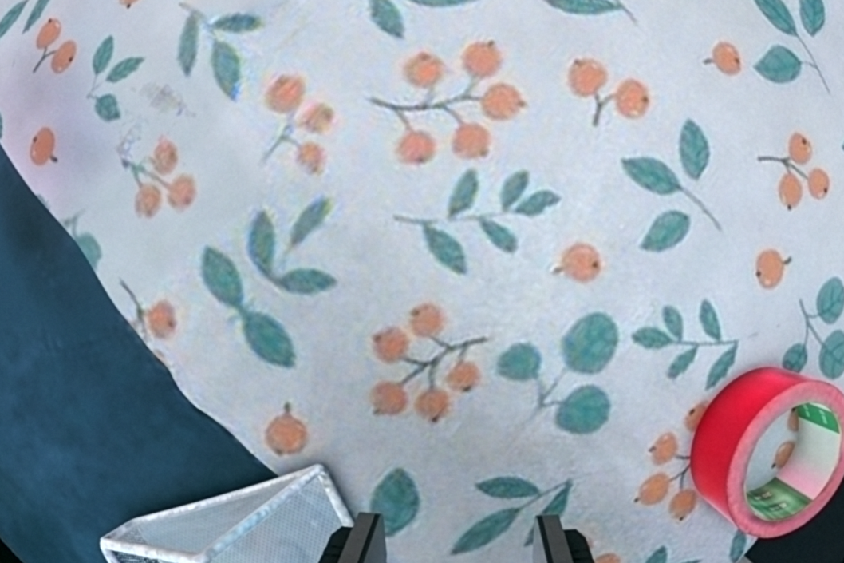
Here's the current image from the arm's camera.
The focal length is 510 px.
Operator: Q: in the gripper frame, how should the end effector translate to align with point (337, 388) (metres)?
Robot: left 0.070 m, then up 0.005 m
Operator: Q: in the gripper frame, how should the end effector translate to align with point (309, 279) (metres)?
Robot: left 0.082 m, then up 0.064 m
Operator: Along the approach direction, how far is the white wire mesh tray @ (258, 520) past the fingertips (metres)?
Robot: 0.061 m
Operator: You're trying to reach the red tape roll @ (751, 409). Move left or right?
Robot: right
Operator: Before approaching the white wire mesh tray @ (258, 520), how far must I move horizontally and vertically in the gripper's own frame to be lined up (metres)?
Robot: left 0.096 m, then down 0.042 m
